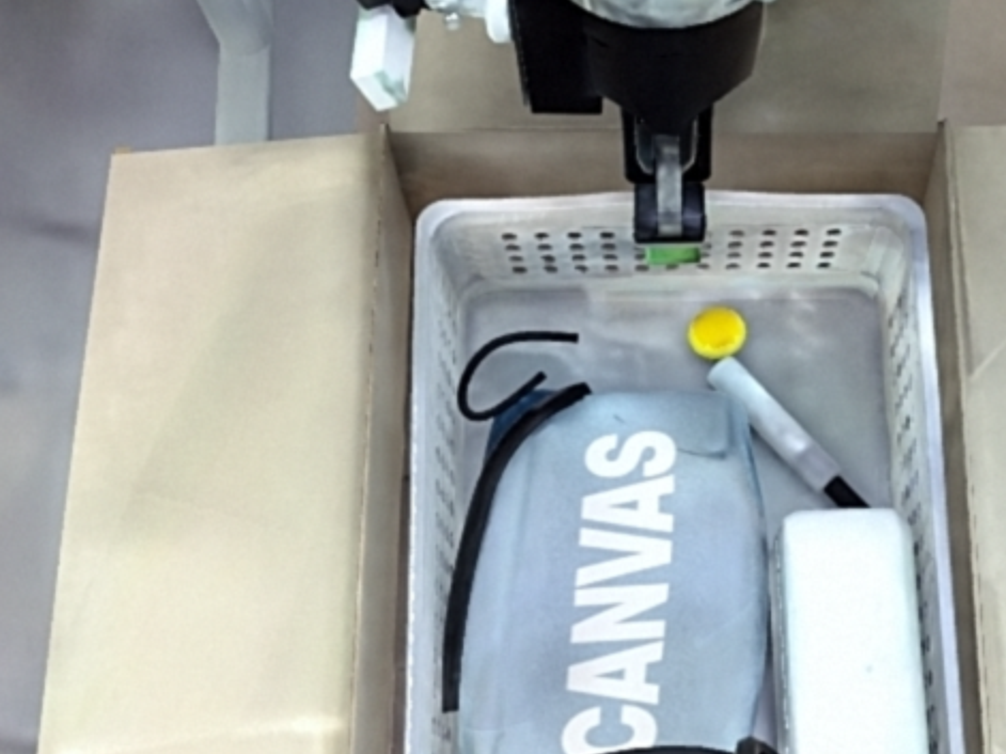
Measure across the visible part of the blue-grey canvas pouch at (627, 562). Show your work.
Actual size ≈ 12.7 cm
Opposite edges: (455, 562), (768, 562)
Size in the image = 768 - 455 = 313 px
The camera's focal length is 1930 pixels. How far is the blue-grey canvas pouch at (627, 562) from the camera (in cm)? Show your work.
Distance from the camera = focal length · actual size / size in the image = 1930 · 12.7 / 313 = 78.3 cm
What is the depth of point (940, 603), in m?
0.753
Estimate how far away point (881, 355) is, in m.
0.861
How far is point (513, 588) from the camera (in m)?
0.770
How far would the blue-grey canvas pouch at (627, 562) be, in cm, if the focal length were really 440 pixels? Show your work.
Distance from the camera = focal length · actual size / size in the image = 440 · 12.7 / 313 = 17.9 cm
